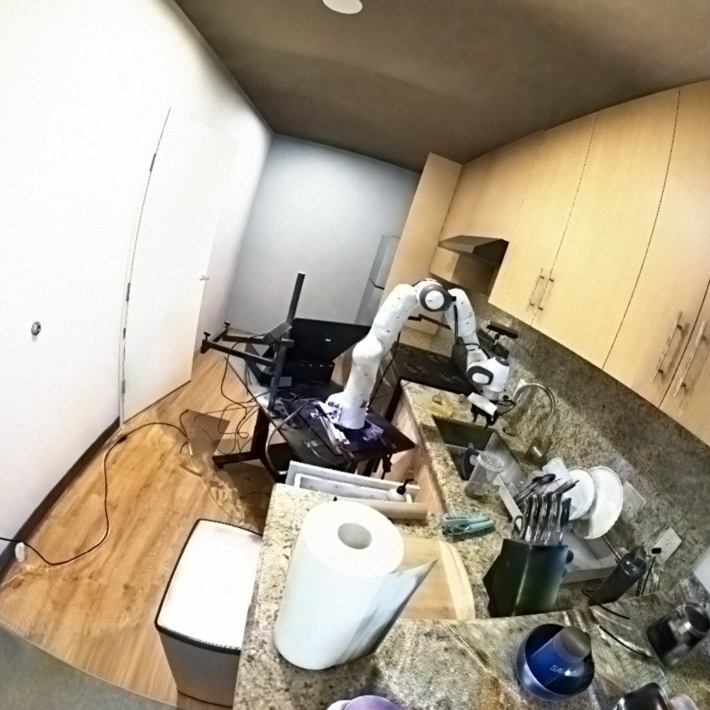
From the camera, how far is the spot at pixel (619, 397)? Reply in plain English. Answer: That's 45.6in.
In this image, which is closer: the wall cupboard door @ (620, 194) or the paper towel roll @ (340, 578)? Reply in plain English. Answer: Should be the paper towel roll.
How far is the spot at pixel (446, 295) from where the picture was taken? Reply in plain English. Answer: Close to 50.3in.
